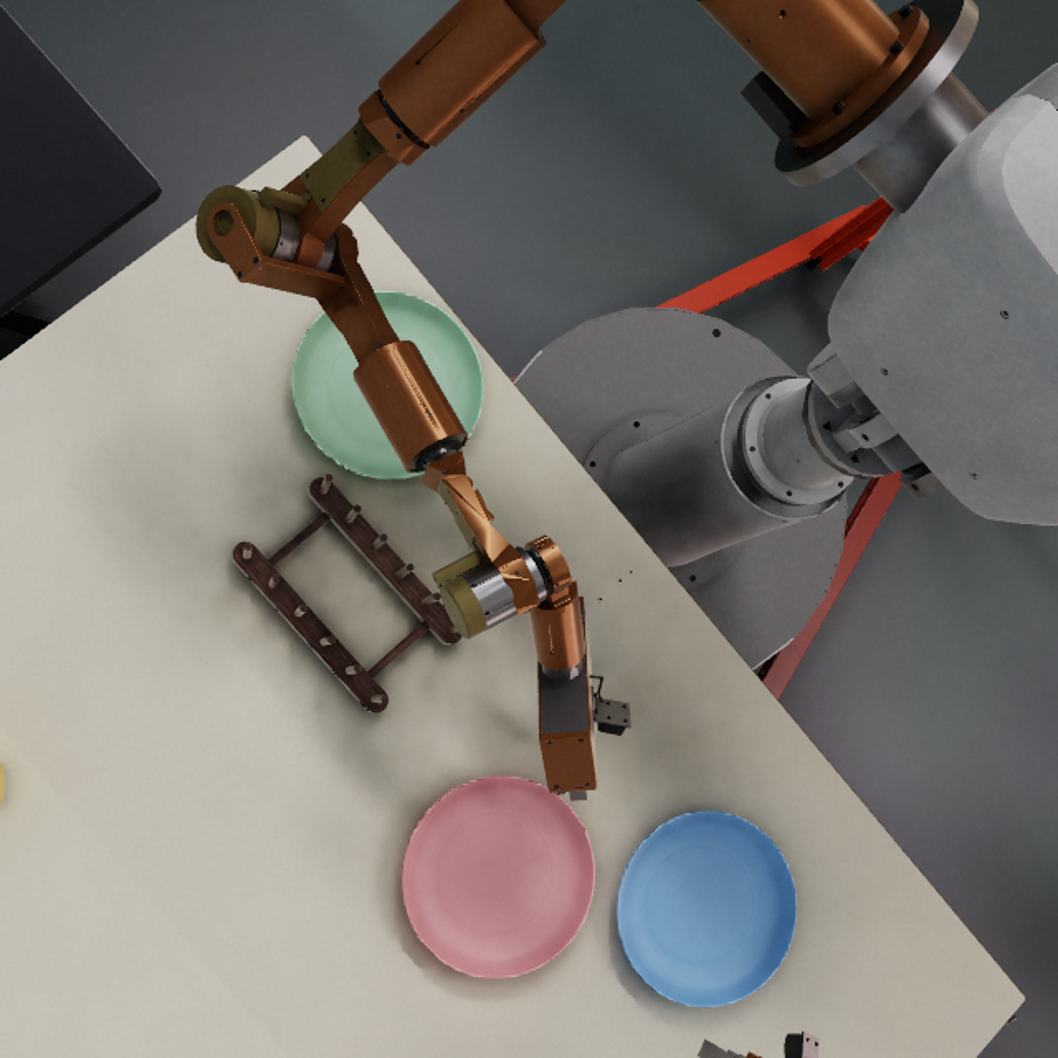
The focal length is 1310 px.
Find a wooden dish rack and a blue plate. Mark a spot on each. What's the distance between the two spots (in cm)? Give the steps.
Wooden dish rack: at (412, 590), depth ≈ 130.5 cm
Blue plate: at (695, 876), depth ≈ 135.1 cm
Difference in the image plane ≈ 41.3 cm
Depth difference = 135.1 − 130.5 = 4.6 cm
Straight-line distance = √(difference in the image plane² + depth difference²) = √(41.3² + 4.6²) = 41.6 cm
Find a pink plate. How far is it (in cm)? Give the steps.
Location: (500, 858)
Opposite edges: (498, 775), (498, 978)
Size in pixels = 978 − 775 = 203 px
Real size ≈ 19.3 cm
Depth = focal length × real size / size in pixels = 1310 × 19.3 / 203 = 124.5 cm
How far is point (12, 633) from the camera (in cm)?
123.3
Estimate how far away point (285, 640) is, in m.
1.290
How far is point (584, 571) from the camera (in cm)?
137.1
